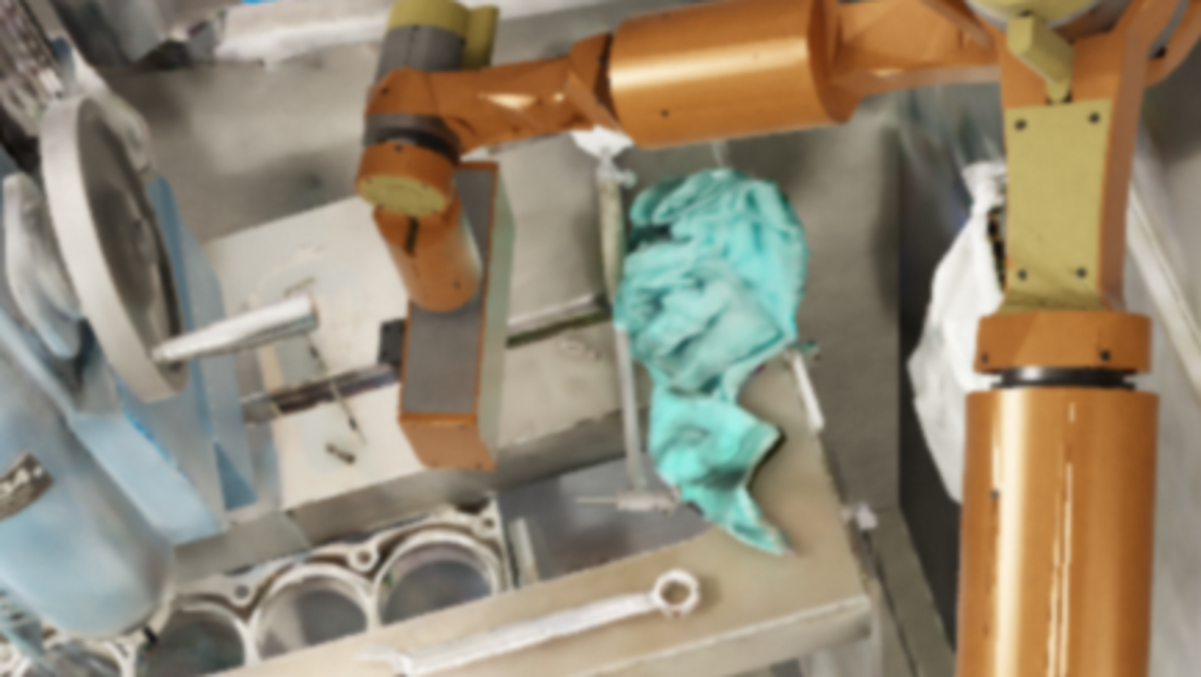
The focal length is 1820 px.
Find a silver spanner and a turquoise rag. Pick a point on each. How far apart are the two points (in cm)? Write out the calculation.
Silver spanner: pixel (414, 667), depth ≈ 117.3 cm
Turquoise rag: pixel (694, 240), depth ≈ 121.9 cm
Difference across the image ≈ 33.8 cm
Depth difference = 121.9 - 117.3 = 4.6 cm
Total distance = √(difference across the image² + depth difference²) = √(33.8² + 4.6²) = 34.1 cm
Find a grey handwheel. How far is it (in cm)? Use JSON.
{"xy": [159, 356], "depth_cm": 94.0}
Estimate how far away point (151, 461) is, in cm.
104.5
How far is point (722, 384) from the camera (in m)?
1.203
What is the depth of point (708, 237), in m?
1.220
